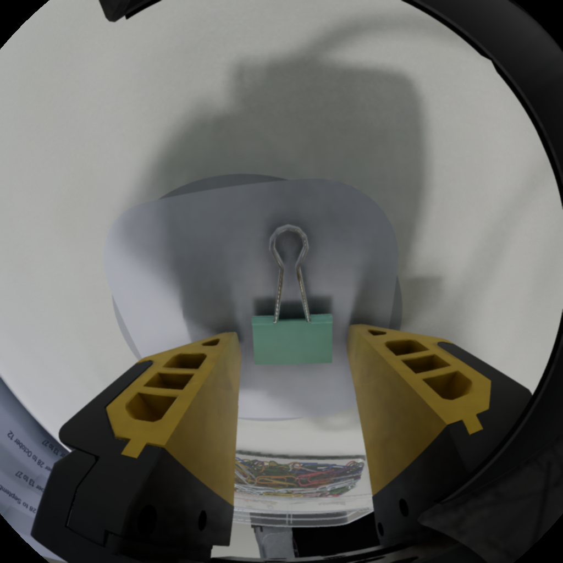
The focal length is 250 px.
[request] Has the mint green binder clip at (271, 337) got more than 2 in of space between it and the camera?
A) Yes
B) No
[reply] A
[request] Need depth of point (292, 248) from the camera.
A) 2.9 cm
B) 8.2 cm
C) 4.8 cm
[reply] B
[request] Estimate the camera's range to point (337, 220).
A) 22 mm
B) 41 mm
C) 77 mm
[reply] C
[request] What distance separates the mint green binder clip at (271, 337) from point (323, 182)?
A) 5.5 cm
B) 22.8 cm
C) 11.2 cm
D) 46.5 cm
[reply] A
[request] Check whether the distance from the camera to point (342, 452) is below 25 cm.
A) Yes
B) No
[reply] A
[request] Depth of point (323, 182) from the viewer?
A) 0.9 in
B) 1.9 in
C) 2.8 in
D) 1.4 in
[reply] C
